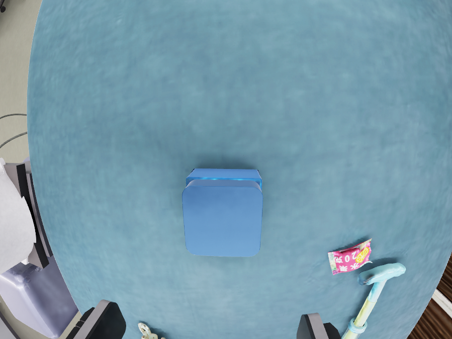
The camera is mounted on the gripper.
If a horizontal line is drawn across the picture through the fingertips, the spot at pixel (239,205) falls above it.
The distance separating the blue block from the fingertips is 82mm.
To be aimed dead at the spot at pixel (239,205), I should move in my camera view up.
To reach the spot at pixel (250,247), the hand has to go right.
